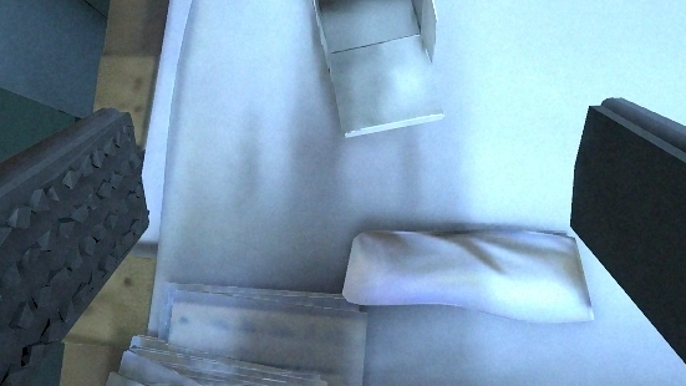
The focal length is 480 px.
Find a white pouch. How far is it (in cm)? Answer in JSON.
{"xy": [380, 270], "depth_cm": 30.0}
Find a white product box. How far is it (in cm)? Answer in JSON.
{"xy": [389, 85], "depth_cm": 21.3}
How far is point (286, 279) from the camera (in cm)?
33.5
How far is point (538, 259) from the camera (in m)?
0.29
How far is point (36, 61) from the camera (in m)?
0.64
